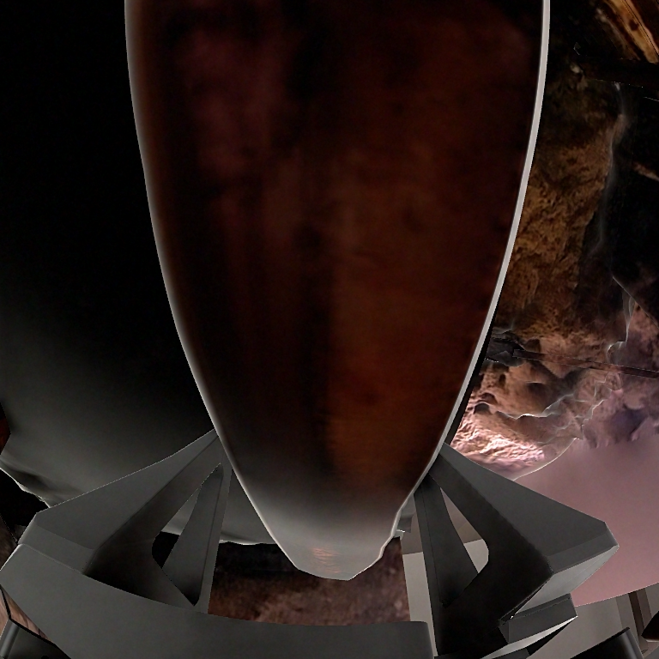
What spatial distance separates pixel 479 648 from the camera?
0.136 feet

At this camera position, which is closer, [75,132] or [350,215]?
[350,215]

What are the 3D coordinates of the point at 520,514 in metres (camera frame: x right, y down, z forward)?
(0.037, 0.036, 0.048)

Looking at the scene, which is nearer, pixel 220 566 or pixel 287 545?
pixel 287 545

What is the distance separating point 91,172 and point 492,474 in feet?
0.487

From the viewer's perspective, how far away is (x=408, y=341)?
0.199 feet

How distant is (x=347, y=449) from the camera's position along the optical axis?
0.269 ft

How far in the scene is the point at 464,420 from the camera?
1664 millimetres

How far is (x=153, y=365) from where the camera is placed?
13.5cm

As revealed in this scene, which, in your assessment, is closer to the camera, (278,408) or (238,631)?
(238,631)

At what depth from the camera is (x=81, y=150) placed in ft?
0.238

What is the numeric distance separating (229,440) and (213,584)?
0.377 m

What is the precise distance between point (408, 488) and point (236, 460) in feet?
0.185

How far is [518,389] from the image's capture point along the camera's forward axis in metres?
1.314

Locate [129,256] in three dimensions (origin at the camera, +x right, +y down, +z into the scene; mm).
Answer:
(-73, -26, 100)

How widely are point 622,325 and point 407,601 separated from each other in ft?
4.797

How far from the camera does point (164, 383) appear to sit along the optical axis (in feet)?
0.469
